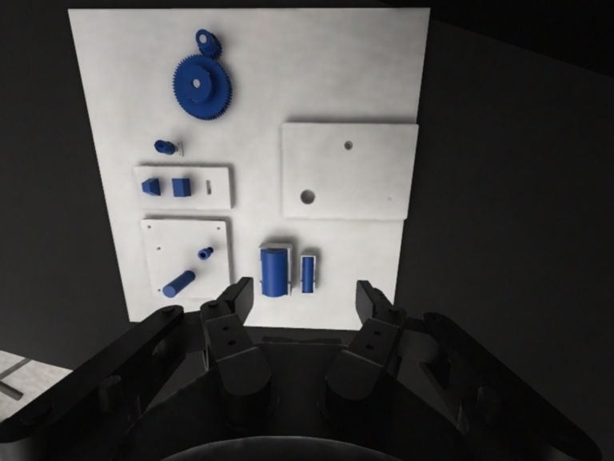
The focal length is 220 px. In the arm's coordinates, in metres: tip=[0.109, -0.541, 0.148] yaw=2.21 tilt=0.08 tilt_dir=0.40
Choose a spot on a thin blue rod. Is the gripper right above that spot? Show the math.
Thin blue rod: pixel (306, 269)
Spot straight below the gripper: (309, 239)
Gap right in the image ≈ -0.002 m
Gap up in the image ≈ -0.037 m
Image right, in the arm's axes = (cos(yaw), sin(yaw)) = (cos(2.21), sin(2.21)) = (-0.597, 0.803)
Image up, in the arm's axes = (-sin(yaw), cos(yaw)) = (-0.803, -0.597)
Move = gap right * image right + gap up * image up = -0.002 * (-0.597, 0.803) + (-0.037) * (-0.803, -0.597) = (0.031, 0.020) m
Goal = tip + move = (0.109, -0.541) + (0.031, 0.020) = (0.140, -0.521) m
Distance to move = sqrt(0.031^2 + 0.020^2) = 0.037 m
Lined up (within 0.02 m)? 0.037 >= 0.02, so no
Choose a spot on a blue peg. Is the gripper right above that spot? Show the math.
Blue peg: pixel (171, 289)
Spot straight below the gripper: (309, 239)
Gap right in the image ≈ -0.157 m
Gap up in the image ≈ -0.052 m
Image right, in the arm's axes = (cos(yaw), sin(yaw)) = (cos(2.21), sin(2.21)) = (-0.597, 0.803)
Image up, in the arm's axes = (-sin(yaw), cos(yaw)) = (-0.803, -0.597)
Move = gap right * image right + gap up * image up = -0.157 * (-0.597, 0.803) + (-0.052) * (-0.803, -0.597) = (0.135, -0.095) m
Goal = tip + move = (0.109, -0.541) + (0.135, -0.095) = (0.244, -0.636) m
Distance to move = sqrt(0.135^2 + (-0.095)^2) = 0.165 m
Lined up (within 0.02 m)? 0.165 >= 0.02, so no
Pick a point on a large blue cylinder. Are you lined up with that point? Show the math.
Large blue cylinder: pixel (277, 279)
Spot straight below the gripper: (309, 239)
Gap right in the image ≈ -0.037 m
Gap up in the image ≈ -0.043 m
Image right, in the arm's axes = (cos(yaw), sin(yaw)) = (cos(2.21), sin(2.21)) = (-0.597, 0.803)
Image up, in the arm's axes = (-sin(yaw), cos(yaw)) = (-0.803, -0.597)
Move = gap right * image right + gap up * image up = -0.037 * (-0.597, 0.803) + (-0.043) * (-0.803, -0.597) = (0.057, -0.004) m
Goal = tip + move = (0.109, -0.541) + (0.057, -0.004) = (0.166, -0.545) m
Distance to move = sqrt(0.057^2 + (-0.004)^2) = 0.057 m
Lined up (within 0.02 m)? 0.057 >= 0.02, so no
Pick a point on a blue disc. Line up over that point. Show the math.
Blue disc: pixel (196, 99)
Spot straight below the gripper: (309, 239)
Gap right in the image ≈ -0.124 m
Gap up in the image ≈ 0.156 m
Image right, in the arm's axes = (cos(yaw), sin(yaw)) = (cos(2.21), sin(2.21)) = (-0.597, 0.803)
Image up, in the arm's axes = (-sin(yaw), cos(yaw)) = (-0.803, -0.597)
Move = gap right * image right + gap up * image up = -0.124 * (-0.597, 0.803) + 0.156 * (-0.803, -0.597) = (-0.051, -0.193) m
Goal = tip + move = (0.109, -0.541) + (-0.051, -0.193) = (0.058, -0.734) m
Distance to move = sqrt((-0.051)^2 + (-0.193)^2) = 0.200 m
Lined up before moving (within 0.02 m)? 0.200 >= 0.02, so no
